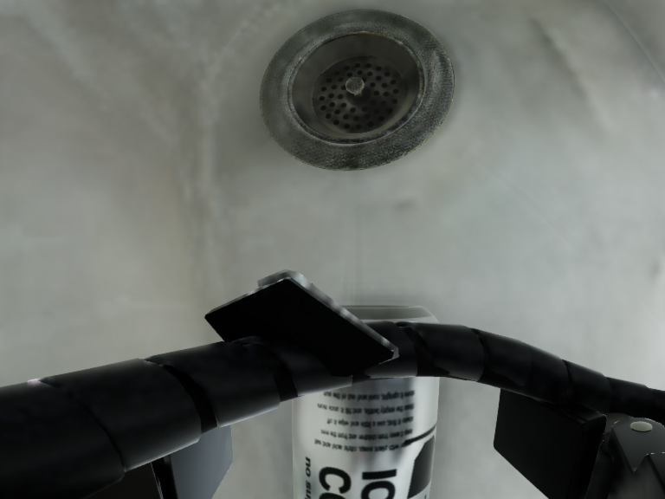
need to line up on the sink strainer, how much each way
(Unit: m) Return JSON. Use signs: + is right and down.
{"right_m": -0.004, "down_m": -0.151}

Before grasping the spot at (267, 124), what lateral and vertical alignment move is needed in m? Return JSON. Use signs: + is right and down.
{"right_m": -0.050, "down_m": -0.133}

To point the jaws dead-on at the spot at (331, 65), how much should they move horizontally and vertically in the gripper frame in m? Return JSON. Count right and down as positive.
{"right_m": -0.013, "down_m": -0.181}

